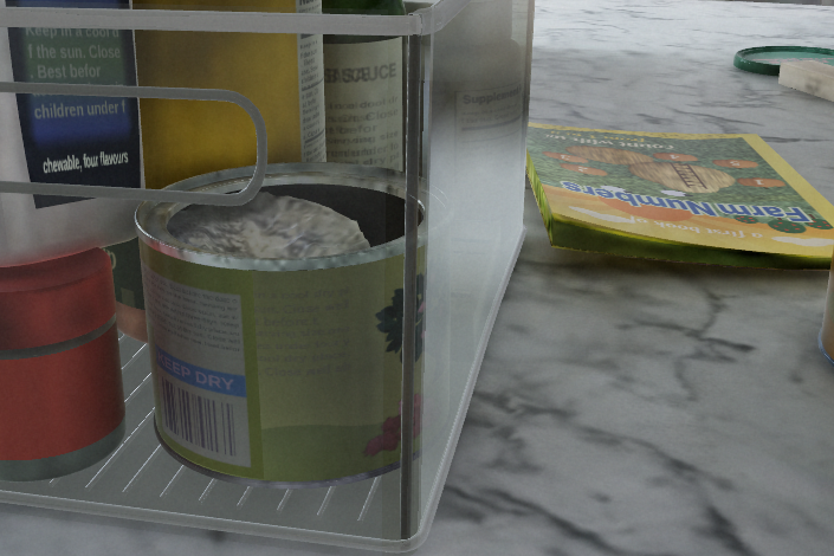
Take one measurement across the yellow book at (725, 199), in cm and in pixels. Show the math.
True span: about 13.2 cm
Opposite edges: (532, 189), (832, 205)
Apparent span = sqrt((832 - 532)^2 + (205 - 189)^2) = 300 px
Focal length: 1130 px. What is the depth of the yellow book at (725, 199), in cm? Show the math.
Depth = focal length * true span / apparent span = 1130 * 13.2 / 300 = 49.7 cm
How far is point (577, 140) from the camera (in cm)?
57.9
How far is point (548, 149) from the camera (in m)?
0.547
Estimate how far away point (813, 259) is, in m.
0.431
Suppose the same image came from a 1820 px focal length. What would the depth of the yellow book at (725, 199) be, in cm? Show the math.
Depth = focal length * true span / apparent span = 1820 * 13.2 / 300 = 80.1 cm
